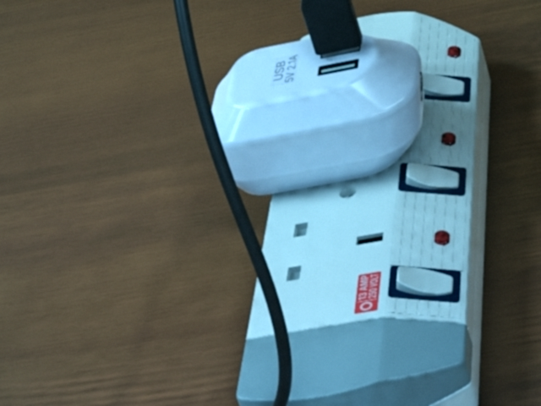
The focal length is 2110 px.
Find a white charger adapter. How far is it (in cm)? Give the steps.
Pixel: (324, 109)
Edge pixels: (308, 38), (334, 182)
Span in pixels = sqrt((334 - 308)^2 + (182 - 38)^2) = 146 px
Physical span ≈ 4.9 cm
Depth = focal length * physical span / span in pixels = 2110 * 4.9 / 146 = 70.8 cm
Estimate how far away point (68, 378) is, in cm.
67.2
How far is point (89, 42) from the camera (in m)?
0.855
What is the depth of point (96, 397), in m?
0.659
